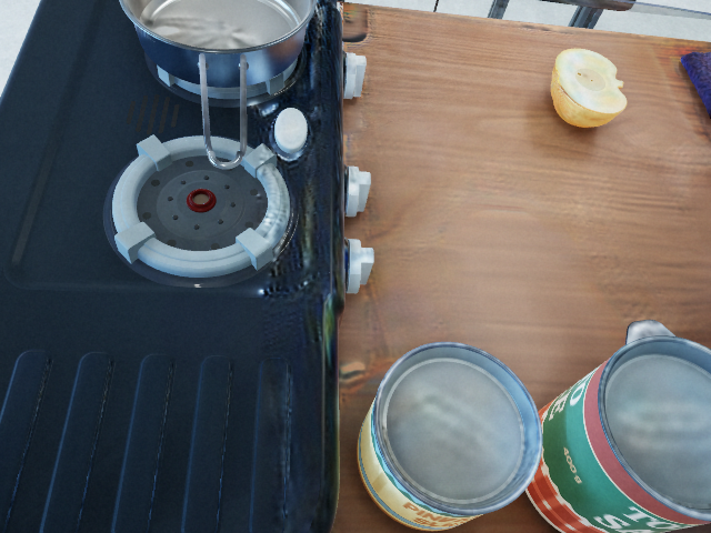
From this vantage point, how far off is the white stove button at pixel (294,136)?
Around 11.8 inches.
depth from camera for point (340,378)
Around 11.1 inches.
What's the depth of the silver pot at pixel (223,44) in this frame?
Around 12.4 inches.
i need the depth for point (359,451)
Around 10.1 inches.
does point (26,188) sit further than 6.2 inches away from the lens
Yes.
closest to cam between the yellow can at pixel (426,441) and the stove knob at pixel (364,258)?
The yellow can.
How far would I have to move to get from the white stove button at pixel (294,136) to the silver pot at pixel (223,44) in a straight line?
Around 2.7 inches.
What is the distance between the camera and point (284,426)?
Around 8.8 inches.
